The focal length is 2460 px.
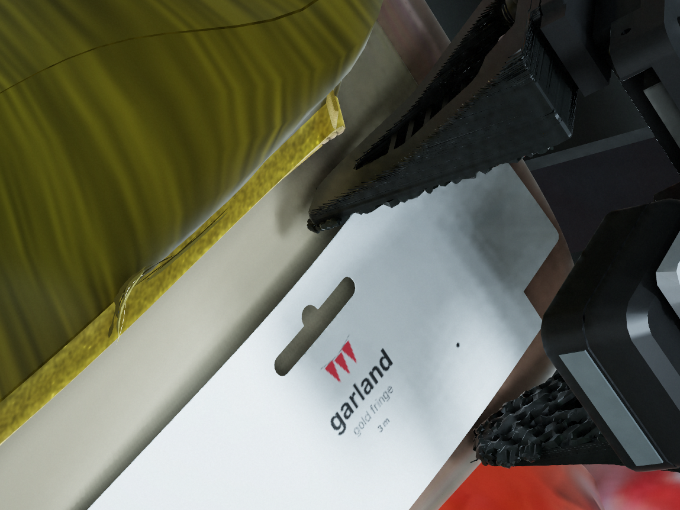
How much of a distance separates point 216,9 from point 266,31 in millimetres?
10

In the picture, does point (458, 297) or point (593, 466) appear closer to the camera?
point (458, 297)

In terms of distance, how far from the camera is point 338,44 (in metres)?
0.47

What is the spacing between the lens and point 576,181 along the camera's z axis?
1116 millimetres

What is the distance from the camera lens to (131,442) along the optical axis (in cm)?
54.2

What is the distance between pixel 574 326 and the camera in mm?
470

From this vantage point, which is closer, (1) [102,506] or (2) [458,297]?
(1) [102,506]

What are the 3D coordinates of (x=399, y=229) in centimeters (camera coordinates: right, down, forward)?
(1.4, -0.6, 58.6)

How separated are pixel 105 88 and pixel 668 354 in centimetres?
12.0

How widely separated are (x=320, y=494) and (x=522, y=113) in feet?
0.35

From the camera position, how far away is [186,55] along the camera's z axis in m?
0.47

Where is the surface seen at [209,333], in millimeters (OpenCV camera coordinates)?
(-30, 18, 559)

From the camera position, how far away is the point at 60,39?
47.1cm

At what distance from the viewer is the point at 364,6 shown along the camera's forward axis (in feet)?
1.58

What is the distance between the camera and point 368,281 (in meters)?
0.58

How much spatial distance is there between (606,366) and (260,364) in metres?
0.11

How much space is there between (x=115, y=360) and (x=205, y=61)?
96 millimetres

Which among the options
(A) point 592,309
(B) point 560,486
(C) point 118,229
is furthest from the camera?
(B) point 560,486

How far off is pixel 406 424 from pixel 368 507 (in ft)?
0.07

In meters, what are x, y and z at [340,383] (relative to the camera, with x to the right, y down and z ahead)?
(0.000, 0.030, 0.567)

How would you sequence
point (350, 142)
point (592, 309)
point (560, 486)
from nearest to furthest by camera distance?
point (592, 309)
point (350, 142)
point (560, 486)

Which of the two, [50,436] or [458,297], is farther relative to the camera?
[458,297]

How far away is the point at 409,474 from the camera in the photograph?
58.1 cm
